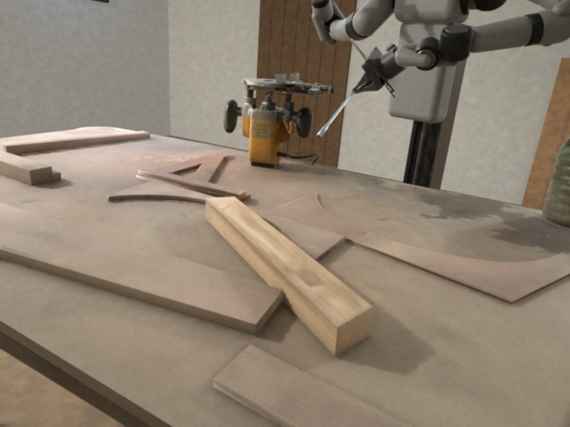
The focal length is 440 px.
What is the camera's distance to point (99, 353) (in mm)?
512

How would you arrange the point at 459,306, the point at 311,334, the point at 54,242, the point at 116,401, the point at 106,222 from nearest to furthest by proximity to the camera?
the point at 116,401 → the point at 311,334 → the point at 459,306 → the point at 54,242 → the point at 106,222

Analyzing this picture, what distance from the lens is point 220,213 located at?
0.811 meters

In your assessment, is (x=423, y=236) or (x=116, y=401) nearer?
(x=116, y=401)

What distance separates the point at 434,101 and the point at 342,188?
0.406 metres

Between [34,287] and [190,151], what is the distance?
888mm

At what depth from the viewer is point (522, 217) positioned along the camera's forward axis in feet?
3.471

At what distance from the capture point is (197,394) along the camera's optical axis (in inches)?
18.18

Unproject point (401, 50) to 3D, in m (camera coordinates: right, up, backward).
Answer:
(0.259, 0.365, -0.973)

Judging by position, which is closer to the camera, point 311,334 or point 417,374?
point 417,374

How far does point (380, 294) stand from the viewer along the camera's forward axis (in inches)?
26.07

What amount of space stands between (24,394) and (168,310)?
1.182 metres

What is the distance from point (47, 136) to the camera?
1547 millimetres

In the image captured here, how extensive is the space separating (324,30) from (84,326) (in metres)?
1.349

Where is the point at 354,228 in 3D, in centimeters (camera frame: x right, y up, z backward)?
(14.2, -3.1, -89.3)

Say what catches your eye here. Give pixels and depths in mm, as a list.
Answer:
- brown curved wooden offcut (526, 282): 724 mm
- pale wooden block (327, 309): 538 mm
- long wooden plank (42, 252): 682 mm

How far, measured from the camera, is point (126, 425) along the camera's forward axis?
1.764 feet

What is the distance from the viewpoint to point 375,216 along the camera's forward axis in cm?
98.7
